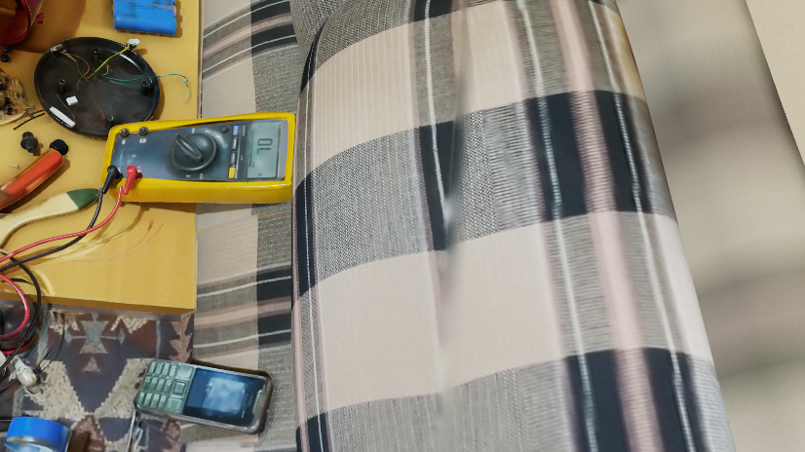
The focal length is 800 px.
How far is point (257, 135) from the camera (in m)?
0.739
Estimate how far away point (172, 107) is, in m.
0.826
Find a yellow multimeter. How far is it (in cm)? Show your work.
Pixel: (250, 151)
Opposite edges: (198, 118), (198, 202)
Apparent size = 202 - 118 = 84 px
Actual size ≈ 8.0 cm
Depth = focal length * actual size / apparent size = 800 * 8.0 / 84 = 76.2 cm
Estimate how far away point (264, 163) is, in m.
0.725
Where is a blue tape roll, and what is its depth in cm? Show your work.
Pixel: (34, 439)
Opposite edges: (7, 430), (68, 445)
Apparent size = sqrt((68 - 7)^2 + (445 - 430)^2) = 63 px
Actual size ≈ 4.7 cm
Depth = focal length * actual size / apparent size = 800 * 4.7 / 63 = 59.7 cm
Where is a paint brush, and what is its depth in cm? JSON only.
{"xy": [6, 223], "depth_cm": 70.3}
